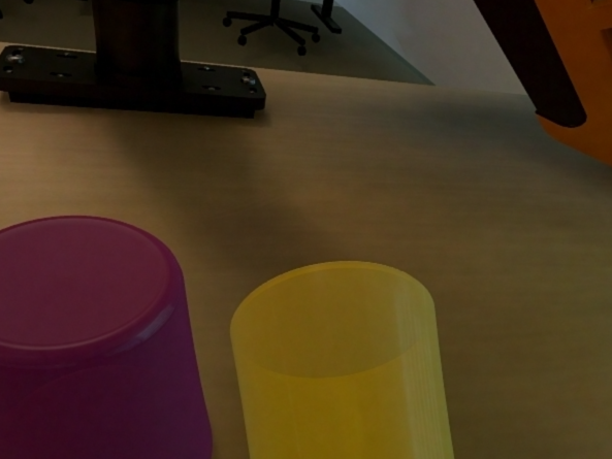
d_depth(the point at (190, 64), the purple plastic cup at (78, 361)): 34 cm
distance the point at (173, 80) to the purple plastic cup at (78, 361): 33 cm
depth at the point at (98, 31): 37 cm
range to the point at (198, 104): 40 cm
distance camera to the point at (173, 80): 40 cm
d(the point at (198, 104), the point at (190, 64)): 7 cm
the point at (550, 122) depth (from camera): 6 cm
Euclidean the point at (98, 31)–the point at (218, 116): 10 cm
